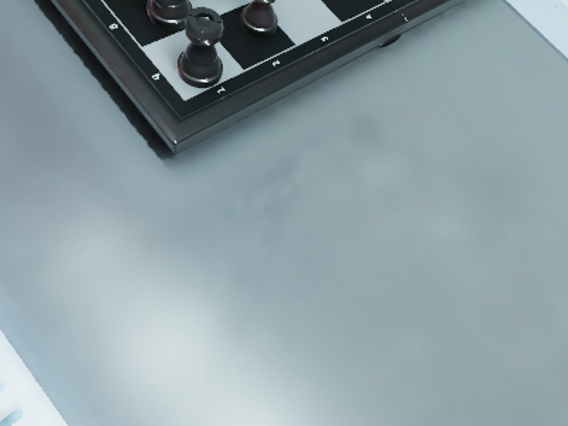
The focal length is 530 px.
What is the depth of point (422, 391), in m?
0.21
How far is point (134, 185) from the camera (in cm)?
22.0
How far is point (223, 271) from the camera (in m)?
0.21
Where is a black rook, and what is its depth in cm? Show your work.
Location: (199, 70)
Opposite edges: (199, 7), (199, 87)
Size in the image = 87 - 7 = 80 px
True size: about 3.4 cm
Depth = focal length * true size / size in the image = 530 * 3.4 / 80 = 22.5 cm
